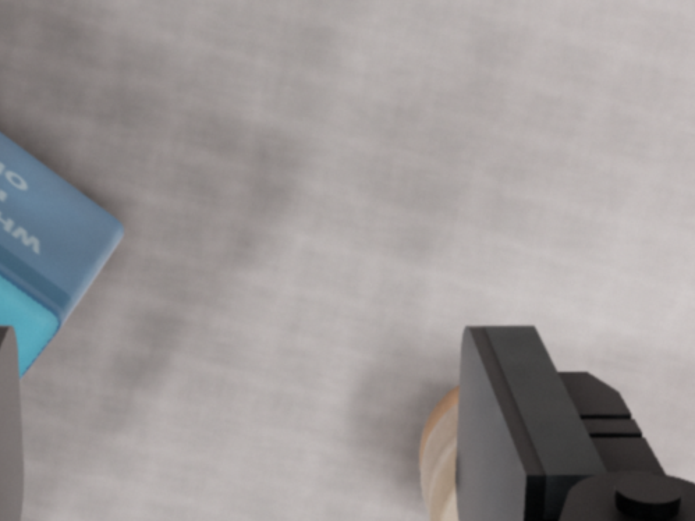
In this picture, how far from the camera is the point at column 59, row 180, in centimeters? Approximately 22.9 centimeters.
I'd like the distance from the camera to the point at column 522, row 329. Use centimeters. Maybe 16.3 centimeters.
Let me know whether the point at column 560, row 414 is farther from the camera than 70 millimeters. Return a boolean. True
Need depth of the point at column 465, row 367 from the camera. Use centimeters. The camera is 16.5 centimeters from the point at column 465, row 367.
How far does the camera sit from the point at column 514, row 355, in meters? The point at column 514, row 355 sits about 0.156 meters away.
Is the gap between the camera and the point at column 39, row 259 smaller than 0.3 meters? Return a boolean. True
